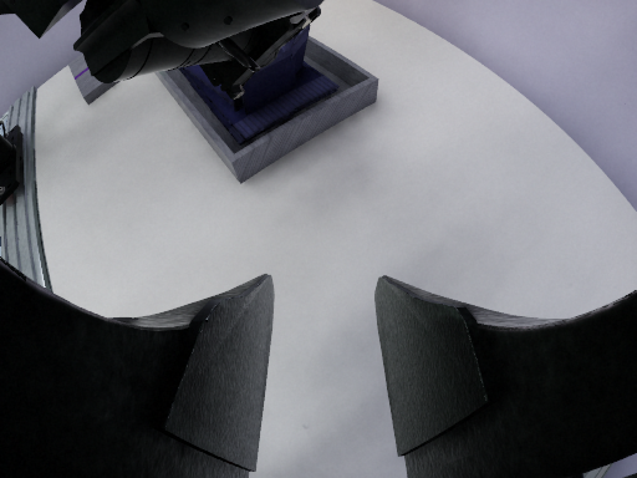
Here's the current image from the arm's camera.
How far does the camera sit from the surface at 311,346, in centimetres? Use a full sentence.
The estimated depth of the surface at 311,346 from the camera is 27.2cm.

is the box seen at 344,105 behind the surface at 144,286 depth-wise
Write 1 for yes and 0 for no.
1

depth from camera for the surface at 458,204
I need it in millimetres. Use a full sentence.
The camera sees the surface at 458,204 at a depth of 324mm.

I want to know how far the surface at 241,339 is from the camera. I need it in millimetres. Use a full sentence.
The surface at 241,339 has a depth from the camera of 72mm.

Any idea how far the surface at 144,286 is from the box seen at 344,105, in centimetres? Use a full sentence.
The 3D distance between the surface at 144,286 and the box seen at 344,105 comes to 29.8cm.

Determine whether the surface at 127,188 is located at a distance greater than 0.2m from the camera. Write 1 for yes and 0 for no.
1

